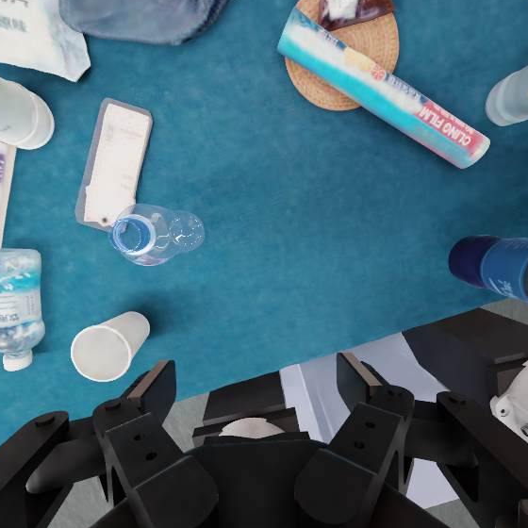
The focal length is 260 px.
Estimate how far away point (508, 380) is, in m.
0.420
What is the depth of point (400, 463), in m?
0.073
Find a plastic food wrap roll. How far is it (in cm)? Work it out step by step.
Pixel: (370, 77)
Opposite edges: (284, 28), (477, 159)
Apparent size = √((477 - 284)² + (159 - 28)²) = 233 px
Actual size ≈ 29.9 cm
Depth = focal length · actual size / apparent size = 260 · 29.9 / 233 = 33.4 cm
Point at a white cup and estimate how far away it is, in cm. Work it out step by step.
Pixel: (129, 331)
Opposite edges: (103, 322), (122, 374)
Apparent size = √((122 - 103)² + (374 - 322)²) = 55 px
Actual size ≈ 6.9 cm
Depth = focal length · actual size / apparent size = 260 · 6.9 / 55 = 32.6 cm
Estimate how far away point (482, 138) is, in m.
0.340
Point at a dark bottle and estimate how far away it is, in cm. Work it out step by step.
Pixel: (516, 278)
Opposite edges: (506, 295), (509, 238)
Apparent size = √((509 - 506)² + (295 - 238)²) = 57 px
Actual size ≈ 5.7 cm
Depth = focal length · actual size / apparent size = 260 · 5.7 / 57 = 26.0 cm
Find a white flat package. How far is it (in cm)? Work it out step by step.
Pixel: (107, 163)
Opposite edges: (99, 228), (130, 104)
Apparent size = √((130 - 99)² + (228 - 104)²) = 128 px
Actual size ≈ 17.4 cm
Depth = focal length · actual size / apparent size = 260 · 17.4 / 128 = 35.3 cm
